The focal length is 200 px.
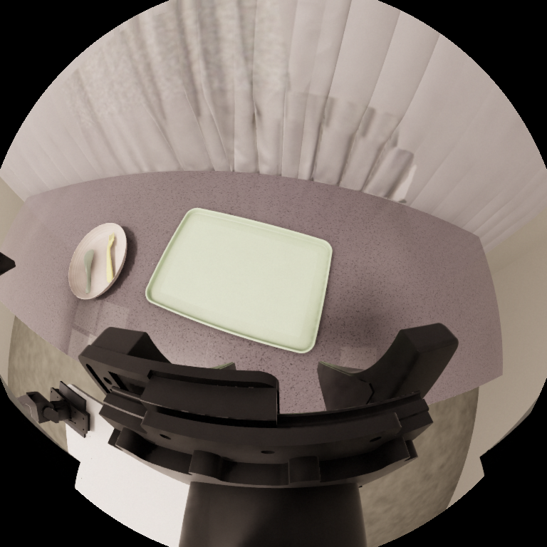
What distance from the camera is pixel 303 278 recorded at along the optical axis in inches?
16.81

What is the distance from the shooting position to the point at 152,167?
0.543 metres

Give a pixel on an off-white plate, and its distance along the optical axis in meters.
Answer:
[119, 246], 0.421 meters

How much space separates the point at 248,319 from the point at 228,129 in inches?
18.92

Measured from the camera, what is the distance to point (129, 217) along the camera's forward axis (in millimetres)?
465

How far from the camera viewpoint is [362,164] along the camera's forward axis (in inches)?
19.04

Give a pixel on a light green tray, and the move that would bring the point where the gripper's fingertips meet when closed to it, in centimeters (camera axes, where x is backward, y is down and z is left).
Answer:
[284,274], offset (-27.7, -7.3, -2.1)

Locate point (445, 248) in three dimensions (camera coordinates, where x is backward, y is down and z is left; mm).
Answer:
(-516, -85, -595)

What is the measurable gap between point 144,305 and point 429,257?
2.563 feet

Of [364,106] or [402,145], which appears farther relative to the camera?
[402,145]

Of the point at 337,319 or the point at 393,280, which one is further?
the point at 393,280

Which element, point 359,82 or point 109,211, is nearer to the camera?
point 359,82

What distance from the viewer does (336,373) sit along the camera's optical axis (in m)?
0.101

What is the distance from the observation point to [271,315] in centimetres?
39.0

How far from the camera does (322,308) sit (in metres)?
0.391

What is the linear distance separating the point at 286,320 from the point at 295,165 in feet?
1.432

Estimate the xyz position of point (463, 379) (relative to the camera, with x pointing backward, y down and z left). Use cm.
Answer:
(-34.1, 30.9, -55.4)

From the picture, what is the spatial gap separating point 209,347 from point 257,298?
0.137 meters

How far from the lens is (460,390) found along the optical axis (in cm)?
32.7
